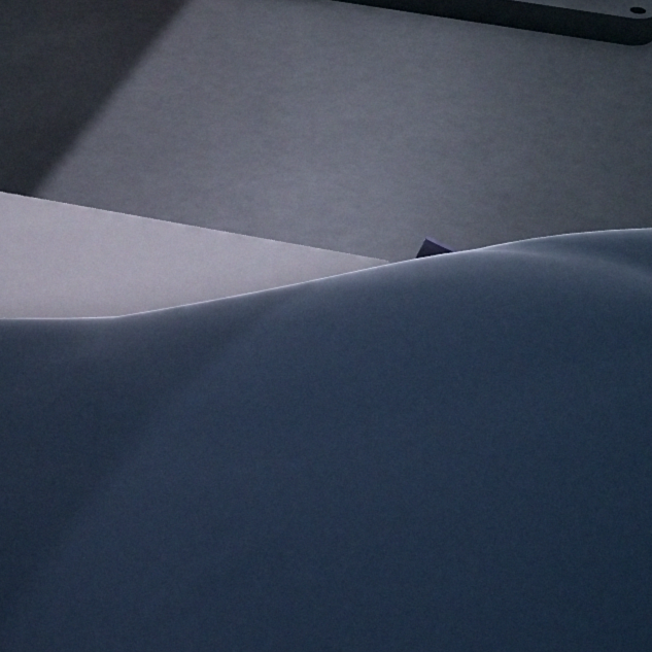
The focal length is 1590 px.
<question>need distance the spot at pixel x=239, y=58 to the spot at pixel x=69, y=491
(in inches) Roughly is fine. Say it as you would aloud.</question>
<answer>Seventeen inches.</answer>
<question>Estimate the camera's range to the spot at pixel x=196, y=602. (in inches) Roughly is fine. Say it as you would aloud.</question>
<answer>Eight inches.</answer>
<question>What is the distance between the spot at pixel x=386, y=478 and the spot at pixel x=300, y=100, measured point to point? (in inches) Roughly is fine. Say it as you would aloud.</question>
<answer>Fifteen inches.</answer>
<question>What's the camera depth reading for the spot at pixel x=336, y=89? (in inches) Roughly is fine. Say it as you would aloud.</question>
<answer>Twenty-three inches.</answer>
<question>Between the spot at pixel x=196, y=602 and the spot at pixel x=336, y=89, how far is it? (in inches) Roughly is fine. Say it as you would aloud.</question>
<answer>Seventeen inches.</answer>
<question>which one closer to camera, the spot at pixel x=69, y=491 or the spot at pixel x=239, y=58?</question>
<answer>The spot at pixel x=69, y=491.</answer>
